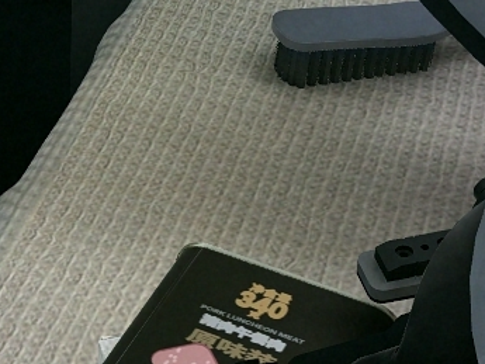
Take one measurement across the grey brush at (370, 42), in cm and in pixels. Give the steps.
True size ≈ 9.5 cm
Edge pixels: (276, 49), (442, 38)
Apparent size = √((442 − 276)² + (49 − 38)²) = 166 px
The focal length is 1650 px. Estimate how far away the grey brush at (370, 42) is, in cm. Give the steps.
Distance from the camera = focal length × true size ÷ apparent size = 1650 × 9.5 ÷ 166 = 94.4 cm
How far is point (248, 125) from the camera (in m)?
0.909
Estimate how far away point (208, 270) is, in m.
0.645
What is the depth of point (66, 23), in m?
1.032
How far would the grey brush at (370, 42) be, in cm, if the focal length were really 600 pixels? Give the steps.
Distance from the camera = focal length × true size ÷ apparent size = 600 × 9.5 ÷ 166 = 34.3 cm
